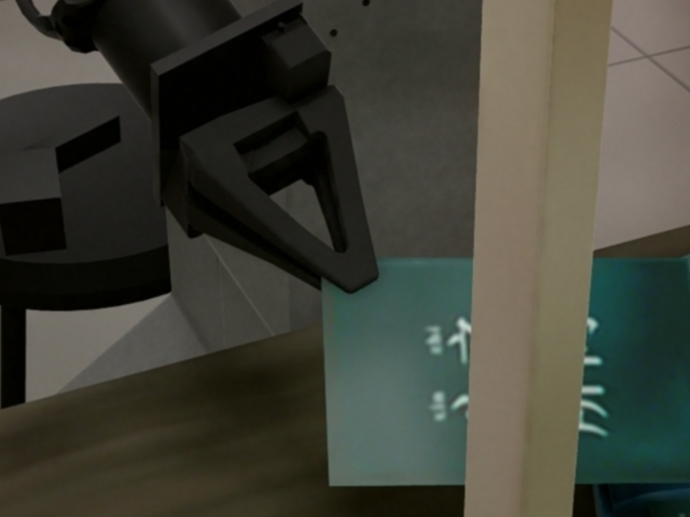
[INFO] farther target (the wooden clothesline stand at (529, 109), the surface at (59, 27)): The surface at (59, 27).
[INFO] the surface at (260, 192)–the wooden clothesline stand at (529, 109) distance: 38 centimetres.
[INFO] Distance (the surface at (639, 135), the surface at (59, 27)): 183 centimetres.
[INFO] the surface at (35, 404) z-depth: 83 centimetres.
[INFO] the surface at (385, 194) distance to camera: 92 centimetres.
